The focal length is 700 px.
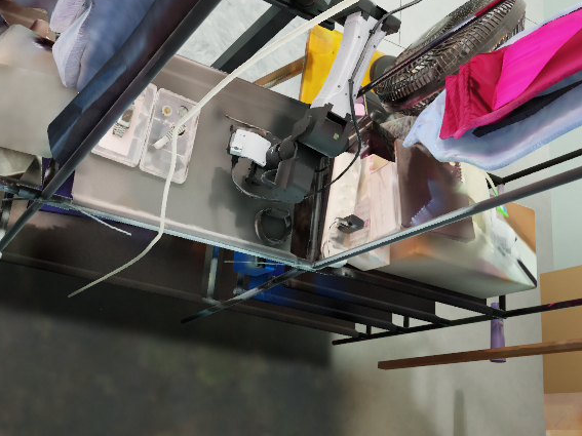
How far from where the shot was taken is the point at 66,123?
97.3 cm

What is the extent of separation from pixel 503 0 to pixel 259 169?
19.89 inches

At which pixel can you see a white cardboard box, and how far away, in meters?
[386,210], 1.415 meters

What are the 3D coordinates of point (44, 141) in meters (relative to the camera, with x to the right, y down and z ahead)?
(-0.414, -0.129, 1.161)

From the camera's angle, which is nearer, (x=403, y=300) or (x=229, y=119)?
(x=229, y=119)

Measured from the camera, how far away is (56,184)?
3.633 feet

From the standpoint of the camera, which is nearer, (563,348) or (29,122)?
(29,122)

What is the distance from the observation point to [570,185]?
2.98 m

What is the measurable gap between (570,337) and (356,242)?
5.168ft

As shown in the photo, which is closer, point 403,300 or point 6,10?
point 6,10

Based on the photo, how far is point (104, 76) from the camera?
87.1 cm

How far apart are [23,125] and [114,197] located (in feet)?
0.69

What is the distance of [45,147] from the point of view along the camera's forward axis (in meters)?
1.17

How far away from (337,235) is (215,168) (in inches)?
11.30

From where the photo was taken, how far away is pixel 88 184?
4.071ft

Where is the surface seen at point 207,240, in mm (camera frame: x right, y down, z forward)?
(-158, 43, 1324)

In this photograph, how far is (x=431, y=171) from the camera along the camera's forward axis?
1.45 m

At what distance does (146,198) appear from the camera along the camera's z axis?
4.247ft
